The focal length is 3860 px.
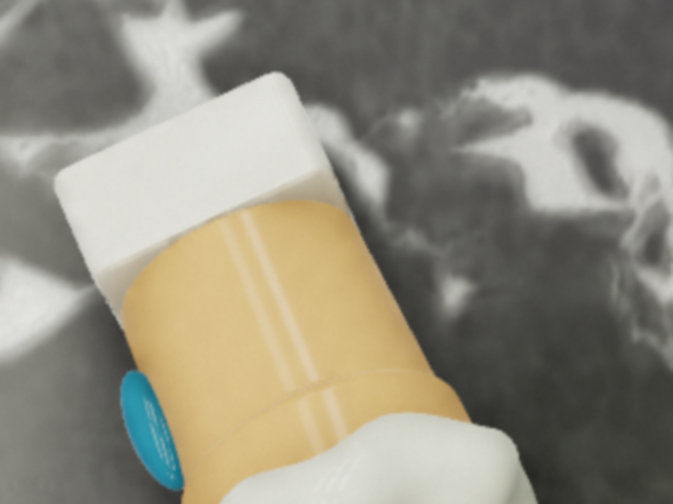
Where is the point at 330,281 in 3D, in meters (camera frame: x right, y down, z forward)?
(-0.001, 0.003, 0.427)

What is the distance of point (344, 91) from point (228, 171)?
1.54 inches

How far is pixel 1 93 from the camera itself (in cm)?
47.5

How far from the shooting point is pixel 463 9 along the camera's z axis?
470 mm

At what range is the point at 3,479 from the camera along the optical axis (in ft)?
1.500

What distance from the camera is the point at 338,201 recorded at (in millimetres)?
438

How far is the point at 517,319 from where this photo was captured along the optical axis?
17.88 inches

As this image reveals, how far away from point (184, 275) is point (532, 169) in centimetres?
5.3

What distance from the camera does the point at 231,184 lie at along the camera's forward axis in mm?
432

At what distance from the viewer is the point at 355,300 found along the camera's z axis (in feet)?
1.402

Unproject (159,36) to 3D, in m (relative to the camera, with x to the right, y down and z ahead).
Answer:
(-0.022, -0.026, 0.475)

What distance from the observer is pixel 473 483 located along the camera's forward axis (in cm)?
41.3

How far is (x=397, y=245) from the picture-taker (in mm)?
460

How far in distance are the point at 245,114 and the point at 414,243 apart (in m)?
0.034

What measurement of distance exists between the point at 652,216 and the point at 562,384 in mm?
23

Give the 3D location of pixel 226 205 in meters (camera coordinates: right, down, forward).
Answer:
(-0.012, -0.005, 0.431)
